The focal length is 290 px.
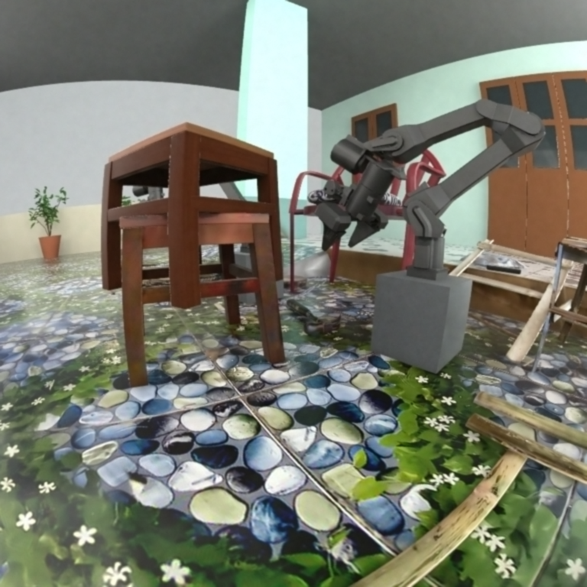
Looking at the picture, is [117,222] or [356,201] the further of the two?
[356,201]

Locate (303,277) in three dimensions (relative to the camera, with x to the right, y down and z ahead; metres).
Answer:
(0.039, -0.063, 1.179)

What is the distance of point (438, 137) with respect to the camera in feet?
1.378

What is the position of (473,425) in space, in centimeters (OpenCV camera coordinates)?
(21.3, 15.6, 27.6)

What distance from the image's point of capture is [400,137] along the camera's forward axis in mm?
437

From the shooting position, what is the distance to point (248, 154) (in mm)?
443

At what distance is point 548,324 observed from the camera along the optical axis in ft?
1.197

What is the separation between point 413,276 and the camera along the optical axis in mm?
487

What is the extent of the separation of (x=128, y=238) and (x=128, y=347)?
0.154 m

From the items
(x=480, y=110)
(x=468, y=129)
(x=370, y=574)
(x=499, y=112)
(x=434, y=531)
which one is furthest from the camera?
(x=468, y=129)

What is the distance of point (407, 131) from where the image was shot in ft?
1.419

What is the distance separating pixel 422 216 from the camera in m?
0.438

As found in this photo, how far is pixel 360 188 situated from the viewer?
0.516 m

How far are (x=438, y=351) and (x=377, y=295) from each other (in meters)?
0.147

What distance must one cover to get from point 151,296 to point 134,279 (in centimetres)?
3.5

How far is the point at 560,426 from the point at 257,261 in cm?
50.2

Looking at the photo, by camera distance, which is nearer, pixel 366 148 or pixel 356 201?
pixel 366 148
